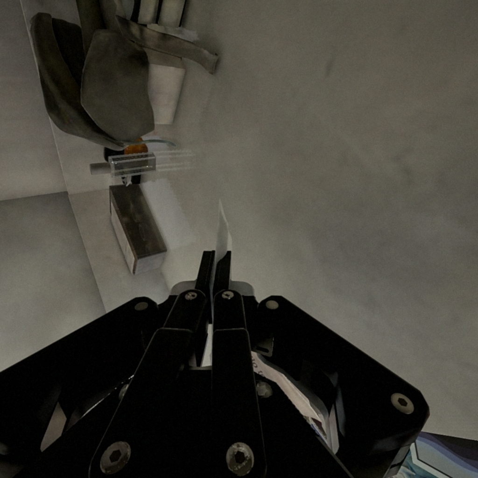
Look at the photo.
Compared with the jaws, the clear rectangular container at x=132, y=165 is off to the left.
Looking down the gripper's axis, the fingertips are behind the clear rectangular container at x=132, y=165 by 0.38 m.
